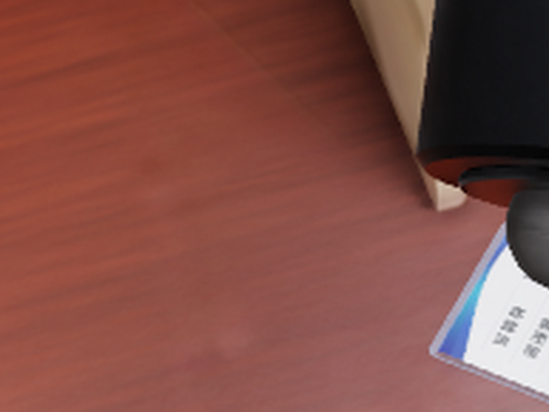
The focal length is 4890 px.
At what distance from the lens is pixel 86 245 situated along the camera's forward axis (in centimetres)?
194.3

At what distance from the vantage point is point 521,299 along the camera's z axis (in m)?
1.921

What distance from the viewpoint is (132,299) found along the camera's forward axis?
6.326 feet

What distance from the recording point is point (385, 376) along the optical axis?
190.6cm

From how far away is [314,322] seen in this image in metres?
1.920

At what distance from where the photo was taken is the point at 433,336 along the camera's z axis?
75.42 inches

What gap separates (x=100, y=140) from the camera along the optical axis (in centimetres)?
197.2

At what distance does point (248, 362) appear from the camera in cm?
191.1

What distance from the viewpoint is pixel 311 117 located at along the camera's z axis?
6.484 feet
